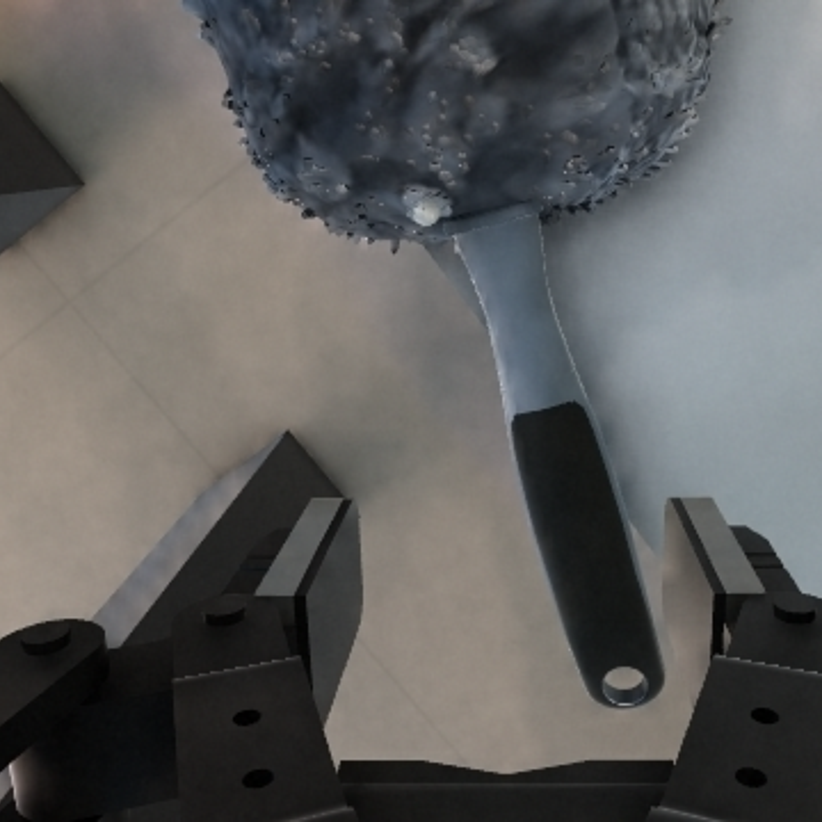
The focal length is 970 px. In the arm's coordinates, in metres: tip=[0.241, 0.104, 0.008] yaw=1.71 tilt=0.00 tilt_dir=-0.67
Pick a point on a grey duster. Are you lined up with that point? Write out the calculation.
Grey duster: at (407, 76)
Where the gripper would land: (514, 414)
Offset right in the picture ≈ -0.021 m
Offset up in the picture ≈ 0.077 m
Picture right, in the arm's axes = (cos(yaw), sin(yaw)) = (cos(1.71), sin(1.71)) = (-0.139, 0.990)
Picture up, in the arm's axes = (-sin(yaw), cos(yaw)) = (-0.990, -0.139)
Move = offset right × picture right + offset up × picture up = -0.021 × (-0.139, 0.990) + 0.077 × (-0.990, -0.139) = (-0.073, -0.031) m
Target = tip + move = (0.241, 0.104) + (-0.073, -0.031) = (0.168, 0.073) m
Length of the move = √((-0.073)² + (-0.031)²) = 0.079 m
Lined up (within 0.02 m)? 0.079 ≥ 0.02, so no
